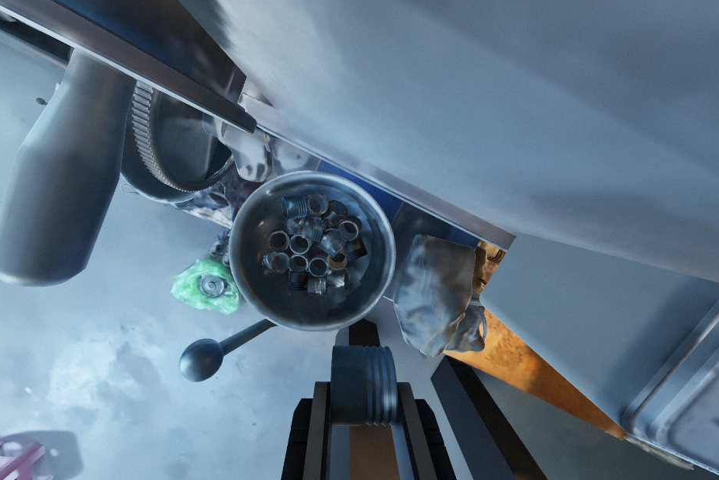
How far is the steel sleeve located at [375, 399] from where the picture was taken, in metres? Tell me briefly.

The camera is separated from the steel sleeve located at [375, 399] by 0.088 m.

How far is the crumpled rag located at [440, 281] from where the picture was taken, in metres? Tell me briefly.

The camera is separated from the crumpled rag located at [440, 281] by 0.276 m.

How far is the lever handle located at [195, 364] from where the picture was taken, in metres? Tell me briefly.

The camera is separated from the lever handle located at [195, 364] by 0.244 m.

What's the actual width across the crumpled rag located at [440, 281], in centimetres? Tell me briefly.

The crumpled rag located at [440, 281] is roughly 9.4 cm across.

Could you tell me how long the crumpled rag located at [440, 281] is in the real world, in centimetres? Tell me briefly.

The overall length of the crumpled rag located at [440, 281] works out to 14.7 cm.

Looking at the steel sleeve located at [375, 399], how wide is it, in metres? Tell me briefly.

In reality, the steel sleeve located at [375, 399] is 0.025 m wide.

